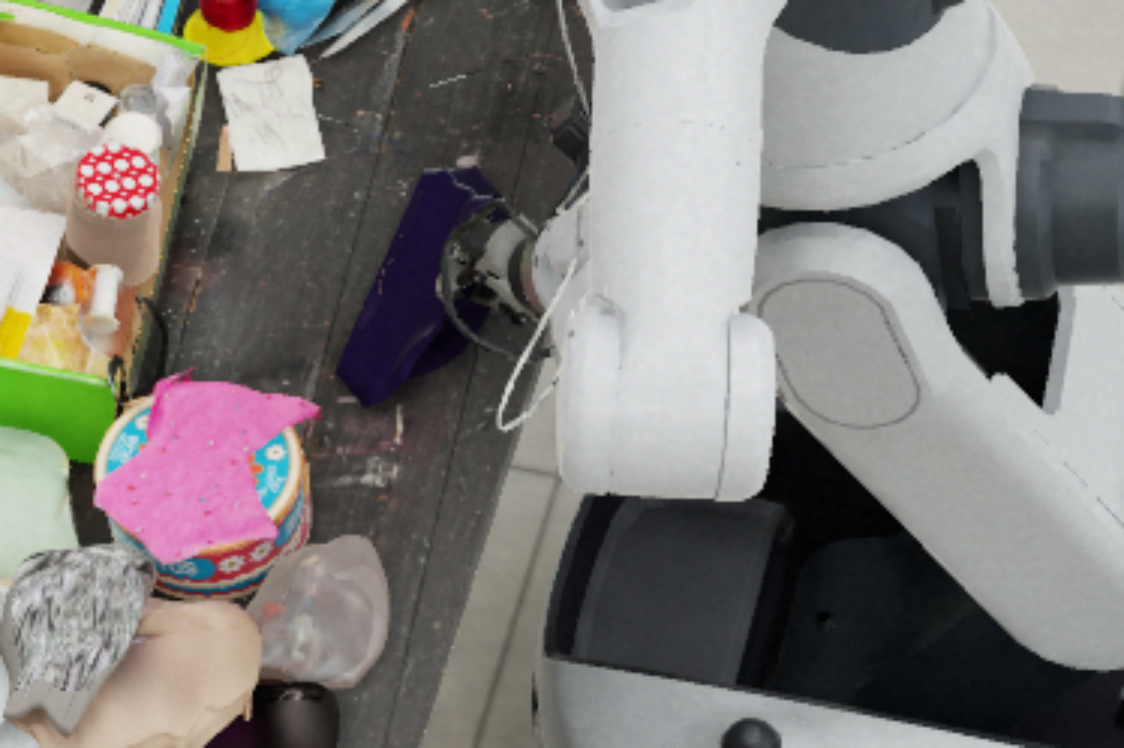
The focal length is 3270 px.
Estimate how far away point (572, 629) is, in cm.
277.8
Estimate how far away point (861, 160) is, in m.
2.13
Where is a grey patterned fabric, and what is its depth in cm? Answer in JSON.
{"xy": [85, 629], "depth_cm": 206.5}
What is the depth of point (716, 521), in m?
2.85
